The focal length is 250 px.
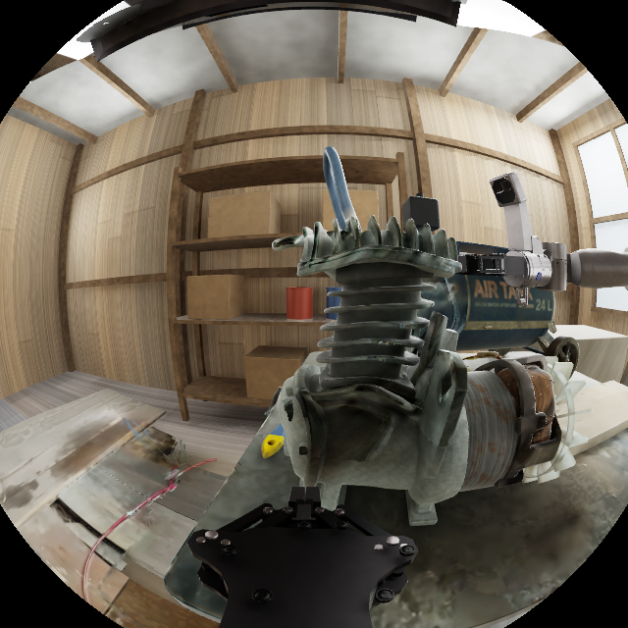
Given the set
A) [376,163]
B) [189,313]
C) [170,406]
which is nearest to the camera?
[376,163]

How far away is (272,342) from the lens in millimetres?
1849

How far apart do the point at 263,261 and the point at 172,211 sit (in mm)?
741

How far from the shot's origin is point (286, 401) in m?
0.186

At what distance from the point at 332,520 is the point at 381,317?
0.131 metres

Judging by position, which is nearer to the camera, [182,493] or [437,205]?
[437,205]

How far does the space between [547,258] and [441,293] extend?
200mm

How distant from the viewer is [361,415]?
0.159 metres

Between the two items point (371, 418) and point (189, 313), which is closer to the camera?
point (371, 418)

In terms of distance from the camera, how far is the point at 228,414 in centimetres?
165.0

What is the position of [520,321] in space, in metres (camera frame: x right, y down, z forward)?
(0.422, 0.015, 0.397)

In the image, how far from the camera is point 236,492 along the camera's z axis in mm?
208

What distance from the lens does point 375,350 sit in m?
0.177

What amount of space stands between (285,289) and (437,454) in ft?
5.621

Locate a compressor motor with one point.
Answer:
(360,426)

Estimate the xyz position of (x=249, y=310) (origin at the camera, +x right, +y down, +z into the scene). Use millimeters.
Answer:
(-475, -25, 1829)

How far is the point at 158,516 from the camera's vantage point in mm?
670

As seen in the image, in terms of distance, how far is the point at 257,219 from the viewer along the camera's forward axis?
1.351 metres
